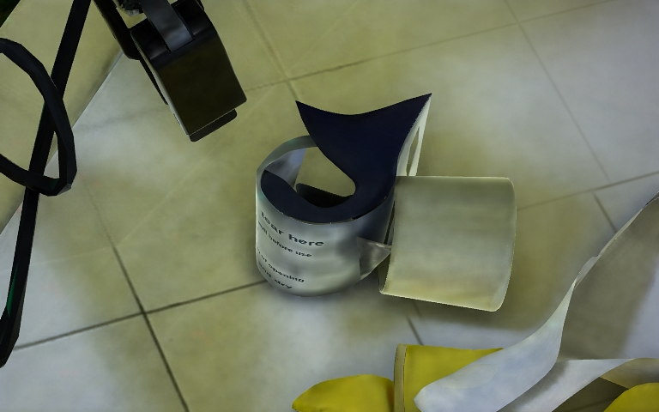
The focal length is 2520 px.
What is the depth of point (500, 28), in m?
1.22
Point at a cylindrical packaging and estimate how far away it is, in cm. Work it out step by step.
Location: (297, 246)
Endpoints: (312, 296), (347, 114)
Span in pixels = sqrt((347 - 312)^2 + (296 - 114)^2) = 185 px
True span: about 8.1 cm
Depth = focal length * true span / span in pixels = 2520 * 8.1 / 185 = 110.3 cm
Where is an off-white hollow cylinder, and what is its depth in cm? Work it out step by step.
Location: (477, 238)
Endpoints: (439, 302), (459, 176)
Span in pixels = sqrt((459 - 439)^2 + (302 - 176)^2) = 128 px
True span: about 5.5 cm
Depth = focal length * true span / span in pixels = 2520 * 5.5 / 128 = 108.3 cm
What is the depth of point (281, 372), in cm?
108.1
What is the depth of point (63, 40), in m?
0.84
